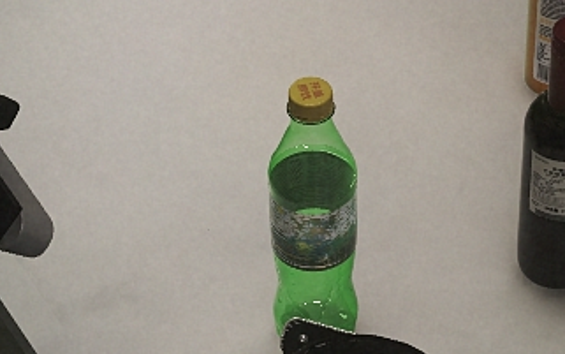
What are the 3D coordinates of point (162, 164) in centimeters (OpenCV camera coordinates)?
(-9.4, -1.0, 199.2)

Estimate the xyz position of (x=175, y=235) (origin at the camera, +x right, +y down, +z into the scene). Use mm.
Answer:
(-82, 44, 1939)

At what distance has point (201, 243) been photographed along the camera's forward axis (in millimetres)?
1932

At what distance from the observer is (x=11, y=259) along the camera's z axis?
192.5 centimetres

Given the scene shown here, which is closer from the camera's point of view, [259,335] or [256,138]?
[259,335]

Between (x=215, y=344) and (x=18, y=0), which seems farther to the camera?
(x=18, y=0)

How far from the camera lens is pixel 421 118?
2.02 meters

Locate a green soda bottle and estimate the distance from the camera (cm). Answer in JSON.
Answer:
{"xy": [305, 192], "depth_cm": 172.4}

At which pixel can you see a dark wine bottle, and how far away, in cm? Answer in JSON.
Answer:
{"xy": [564, 177], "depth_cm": 180.1}

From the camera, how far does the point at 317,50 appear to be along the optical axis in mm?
2080

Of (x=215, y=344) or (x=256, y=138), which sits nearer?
(x=215, y=344)

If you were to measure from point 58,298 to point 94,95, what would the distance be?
0.22m

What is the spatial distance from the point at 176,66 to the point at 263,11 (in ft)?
0.31

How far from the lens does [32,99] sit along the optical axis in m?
2.05

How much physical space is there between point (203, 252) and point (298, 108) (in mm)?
267

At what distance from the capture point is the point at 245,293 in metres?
1.90

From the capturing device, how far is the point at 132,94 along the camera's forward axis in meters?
2.05

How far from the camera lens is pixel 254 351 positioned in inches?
73.04

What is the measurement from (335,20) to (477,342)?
0.37m
